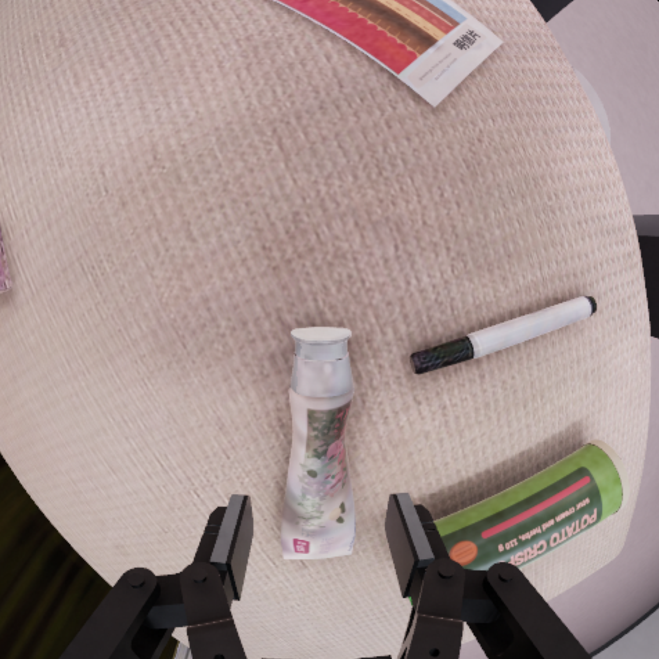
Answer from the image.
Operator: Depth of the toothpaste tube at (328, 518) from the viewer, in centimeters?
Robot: 19.0
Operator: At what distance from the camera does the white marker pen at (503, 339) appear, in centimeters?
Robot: 18.7
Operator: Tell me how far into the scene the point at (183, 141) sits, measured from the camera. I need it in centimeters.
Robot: 16.9
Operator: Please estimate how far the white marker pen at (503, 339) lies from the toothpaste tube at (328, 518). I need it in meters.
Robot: 0.154
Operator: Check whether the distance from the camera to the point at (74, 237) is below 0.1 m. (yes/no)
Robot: No
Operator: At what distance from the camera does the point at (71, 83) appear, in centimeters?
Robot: 14.9
